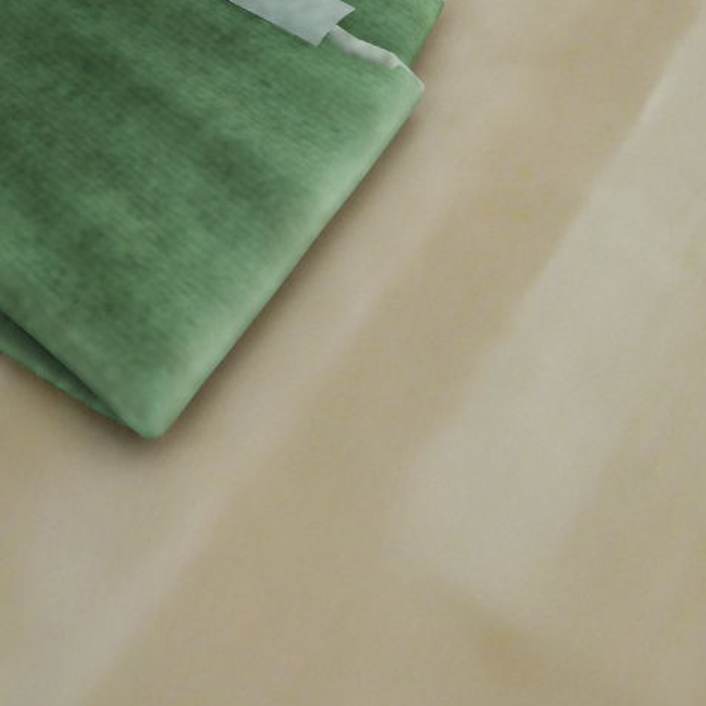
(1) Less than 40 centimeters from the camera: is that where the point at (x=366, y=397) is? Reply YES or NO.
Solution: YES
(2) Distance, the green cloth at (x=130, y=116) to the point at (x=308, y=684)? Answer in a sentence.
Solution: Measured point to point, the green cloth at (x=130, y=116) and the point at (x=308, y=684) are 9.4 centimeters apart.
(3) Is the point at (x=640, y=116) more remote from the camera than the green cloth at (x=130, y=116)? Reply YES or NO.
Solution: YES
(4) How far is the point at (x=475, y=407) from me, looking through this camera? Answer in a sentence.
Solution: The estimated depth of the point at (x=475, y=407) from the camera is 17.8 centimeters.
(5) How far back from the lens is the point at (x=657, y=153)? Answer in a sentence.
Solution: From the lens, the point at (x=657, y=153) is about 21.1 centimeters away.
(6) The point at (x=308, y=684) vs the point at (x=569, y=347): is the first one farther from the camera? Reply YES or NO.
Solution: NO
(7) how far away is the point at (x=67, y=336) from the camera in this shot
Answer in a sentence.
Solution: The image puts the point at (x=67, y=336) at a depth of 16.3 centimeters.
